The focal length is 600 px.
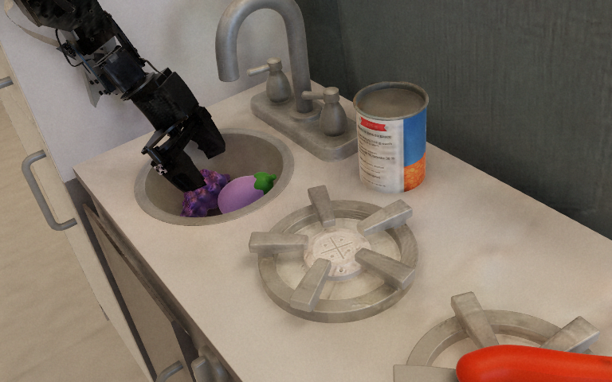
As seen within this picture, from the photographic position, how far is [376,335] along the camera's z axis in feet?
1.422

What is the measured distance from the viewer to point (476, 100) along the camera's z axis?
60.7 cm

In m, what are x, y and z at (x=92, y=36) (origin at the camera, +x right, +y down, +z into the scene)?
(-0.187, -0.136, 0.528)

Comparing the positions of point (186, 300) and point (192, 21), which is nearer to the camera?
point (186, 300)

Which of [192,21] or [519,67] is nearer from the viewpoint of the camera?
[519,67]

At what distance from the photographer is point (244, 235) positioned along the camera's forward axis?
533 mm

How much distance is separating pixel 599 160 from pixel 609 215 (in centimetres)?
5.6

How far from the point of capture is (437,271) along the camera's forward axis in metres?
0.475

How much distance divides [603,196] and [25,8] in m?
0.511

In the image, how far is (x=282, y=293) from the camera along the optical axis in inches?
18.11

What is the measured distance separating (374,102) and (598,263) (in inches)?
8.87

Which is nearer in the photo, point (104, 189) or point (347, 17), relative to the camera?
point (104, 189)

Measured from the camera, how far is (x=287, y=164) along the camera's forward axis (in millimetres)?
609

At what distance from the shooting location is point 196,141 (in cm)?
62.4

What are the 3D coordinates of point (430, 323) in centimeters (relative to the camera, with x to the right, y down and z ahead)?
(9.0, 9.6, 43.6)

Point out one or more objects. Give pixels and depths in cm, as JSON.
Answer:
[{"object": "tap handle", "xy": [336, 119], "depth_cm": 60.1}, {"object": "tin can", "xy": [390, 151], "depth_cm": 52.8}, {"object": "cupboard door", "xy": [149, 322], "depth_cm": 65.6}, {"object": "spout", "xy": [242, 7], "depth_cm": 53.6}]

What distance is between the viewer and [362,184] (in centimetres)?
57.2

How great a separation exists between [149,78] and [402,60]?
0.281 meters
